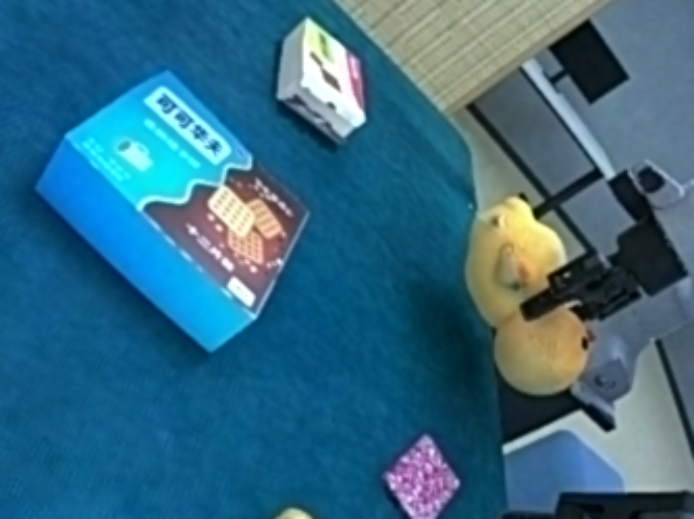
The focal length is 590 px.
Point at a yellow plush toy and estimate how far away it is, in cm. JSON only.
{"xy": [503, 250], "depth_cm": 58.0}
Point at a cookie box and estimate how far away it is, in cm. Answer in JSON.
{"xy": [158, 202], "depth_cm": 33.6}
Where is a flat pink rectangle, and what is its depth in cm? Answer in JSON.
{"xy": [414, 484], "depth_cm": 46.4}
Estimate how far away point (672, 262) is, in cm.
52.8
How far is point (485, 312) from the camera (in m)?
0.629
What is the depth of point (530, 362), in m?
0.574
